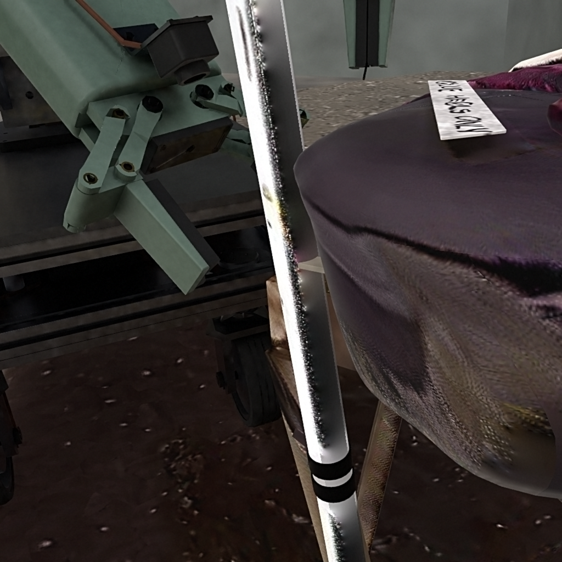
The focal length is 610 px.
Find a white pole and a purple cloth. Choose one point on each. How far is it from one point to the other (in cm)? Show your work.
White pole: pixel (320, 380), depth ~ 30.9 cm
Purple cloth: pixel (521, 81), depth ~ 25.0 cm
Gap across the image ~ 15.3 cm
Depth gap = 30.9 - 25.0 = 5.9 cm
Straight-line distance = sqrt(gap across the image**2 + depth gap**2) = sqrt(15.3**2 + 5.9**2) = 16.4 cm
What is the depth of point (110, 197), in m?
0.27
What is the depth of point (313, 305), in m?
0.29
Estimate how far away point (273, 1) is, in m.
0.24
